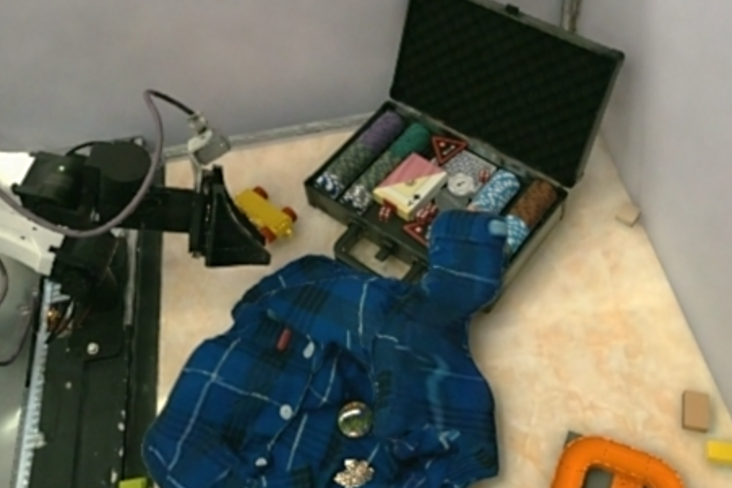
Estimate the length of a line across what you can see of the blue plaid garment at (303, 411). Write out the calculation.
Actual size ≈ 41.4 cm
Edges: (144, 463), (471, 357)
Apparent size = √((471 − 144)² + (463 − 357)²) = 344 px
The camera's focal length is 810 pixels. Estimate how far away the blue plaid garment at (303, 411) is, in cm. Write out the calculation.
Distance = focal length × actual size ÷ apparent size = 810 × 41.4 ÷ 344 = 97.5 cm
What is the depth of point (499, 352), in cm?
107.2
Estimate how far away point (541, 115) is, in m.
1.18
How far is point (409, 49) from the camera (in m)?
1.28
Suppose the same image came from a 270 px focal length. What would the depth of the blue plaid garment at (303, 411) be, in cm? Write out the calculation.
Distance = focal length × actual size ÷ apparent size = 270 × 41.4 ÷ 344 = 32.5 cm
